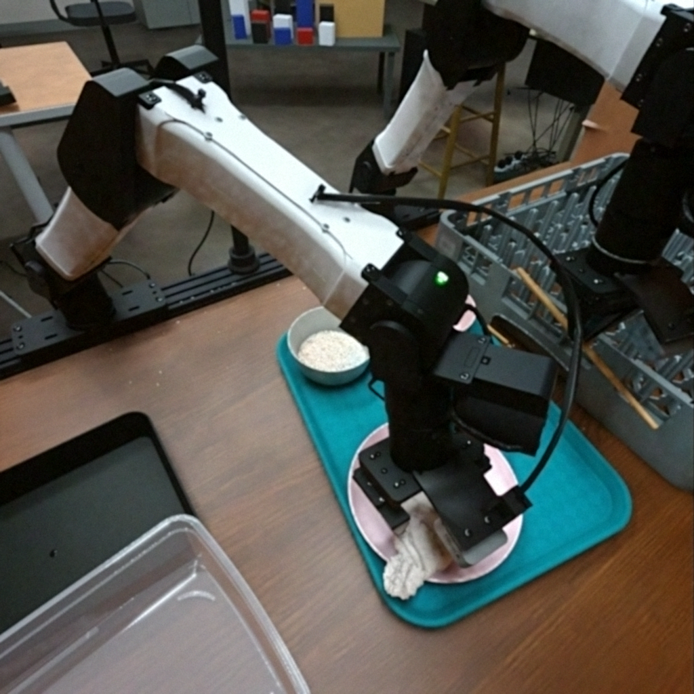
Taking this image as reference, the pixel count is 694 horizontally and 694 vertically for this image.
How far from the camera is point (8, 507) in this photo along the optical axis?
470mm

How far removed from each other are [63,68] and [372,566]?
177.8cm

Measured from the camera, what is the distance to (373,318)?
28.3 centimetres

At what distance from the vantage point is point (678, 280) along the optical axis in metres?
0.382

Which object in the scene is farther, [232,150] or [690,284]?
[690,284]

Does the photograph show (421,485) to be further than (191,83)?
Yes

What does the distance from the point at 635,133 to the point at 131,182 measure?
1.217ft

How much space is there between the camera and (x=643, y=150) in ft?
1.106

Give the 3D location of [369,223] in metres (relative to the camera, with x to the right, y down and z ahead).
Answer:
(0.015, -0.081, 0.288)

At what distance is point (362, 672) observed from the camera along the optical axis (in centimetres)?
38.3

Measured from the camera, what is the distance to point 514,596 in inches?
16.78

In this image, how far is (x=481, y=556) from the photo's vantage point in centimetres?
33.5

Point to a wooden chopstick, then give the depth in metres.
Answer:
[631,400], 0.427 metres

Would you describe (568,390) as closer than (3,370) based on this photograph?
Yes

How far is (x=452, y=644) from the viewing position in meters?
0.399

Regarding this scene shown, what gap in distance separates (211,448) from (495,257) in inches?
18.25

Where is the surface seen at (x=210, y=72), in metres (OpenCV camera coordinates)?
(-0.095, -0.190, 0.302)

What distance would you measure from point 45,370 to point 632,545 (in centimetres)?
75.2
